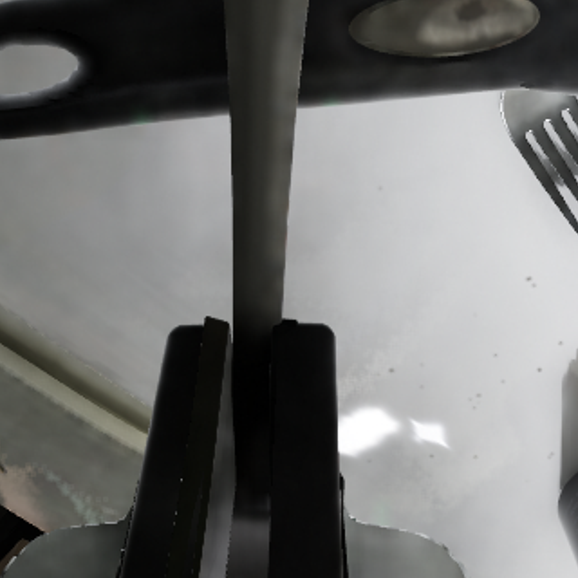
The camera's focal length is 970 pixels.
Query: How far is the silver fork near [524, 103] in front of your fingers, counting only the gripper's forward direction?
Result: Approx. 20.5 centimetres.
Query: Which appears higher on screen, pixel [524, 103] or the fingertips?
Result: Pixel [524, 103].
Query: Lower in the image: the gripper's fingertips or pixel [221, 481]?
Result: Pixel [221, 481].
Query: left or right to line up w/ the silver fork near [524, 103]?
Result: right
